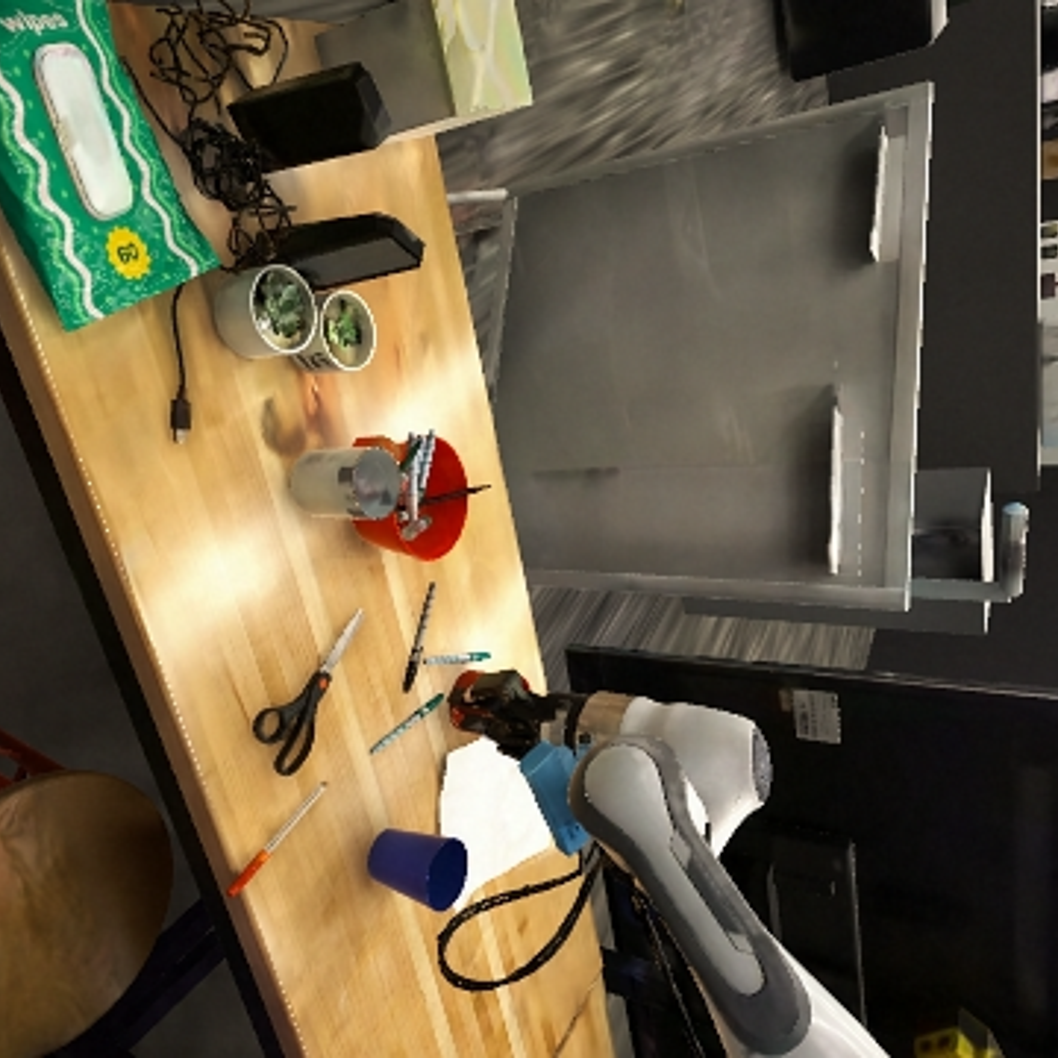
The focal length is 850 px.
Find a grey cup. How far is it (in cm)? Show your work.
Pixel: (371, 489)
Opposite edges: (291, 483), (402, 483)
Span in the image = 402 - 291 = 111 px
True span ≈ 11.2 cm
Distance = focal length * true span / span in the image = 850 * 11.2 / 111 = 85.8 cm
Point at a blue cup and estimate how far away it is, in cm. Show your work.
Pixel: (424, 868)
Opposite edges: (376, 839), (463, 883)
Span in the image = sqrt((463 - 376)^2 + (883 - 839)^2) = 97 px
True span ≈ 11.4 cm
Distance = focal length * true span / span in the image = 850 * 11.4 / 97 = 99.9 cm
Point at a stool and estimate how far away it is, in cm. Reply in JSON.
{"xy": [77, 868], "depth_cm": 102.5}
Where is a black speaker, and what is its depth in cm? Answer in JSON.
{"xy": [298, 116], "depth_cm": 77.2}
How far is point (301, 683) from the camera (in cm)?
89.3
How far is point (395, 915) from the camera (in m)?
1.03
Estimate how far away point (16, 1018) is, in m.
0.97
